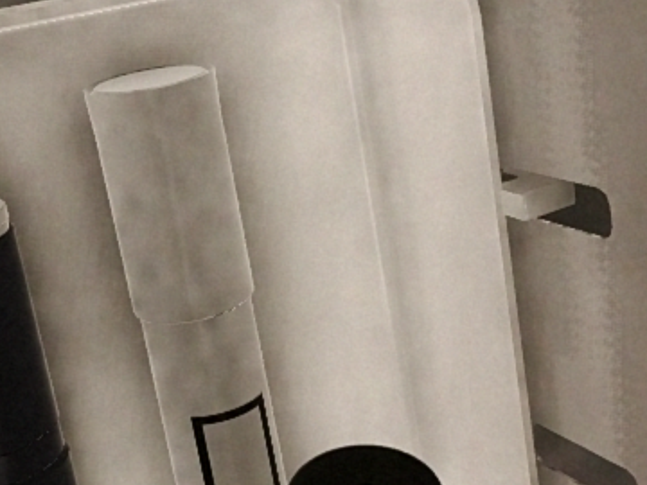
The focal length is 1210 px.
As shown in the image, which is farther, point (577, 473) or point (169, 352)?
point (577, 473)

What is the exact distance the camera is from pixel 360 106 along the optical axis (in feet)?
0.606

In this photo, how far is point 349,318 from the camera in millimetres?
193

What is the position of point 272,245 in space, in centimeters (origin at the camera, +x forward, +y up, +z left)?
(18.4, 0.0, 0.8)

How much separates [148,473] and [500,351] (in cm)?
5.6

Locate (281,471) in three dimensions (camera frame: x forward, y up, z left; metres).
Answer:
(0.177, -0.033, 0.006)

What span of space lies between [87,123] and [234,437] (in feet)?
0.158

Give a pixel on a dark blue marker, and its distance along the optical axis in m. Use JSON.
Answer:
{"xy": [2, 387], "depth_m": 0.153}

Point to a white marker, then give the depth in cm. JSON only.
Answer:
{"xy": [214, 421], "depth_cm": 16.8}

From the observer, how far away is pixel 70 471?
0.164 m

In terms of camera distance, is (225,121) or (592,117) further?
(225,121)

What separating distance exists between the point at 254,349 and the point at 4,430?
0.035 metres

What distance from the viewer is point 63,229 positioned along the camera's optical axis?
0.556 ft

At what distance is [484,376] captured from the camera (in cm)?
18.2

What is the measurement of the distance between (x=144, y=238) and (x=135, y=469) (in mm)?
41

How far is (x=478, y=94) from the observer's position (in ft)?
0.533

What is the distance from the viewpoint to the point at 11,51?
0.161 metres

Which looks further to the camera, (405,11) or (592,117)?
(405,11)

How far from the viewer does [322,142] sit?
18.4 centimetres
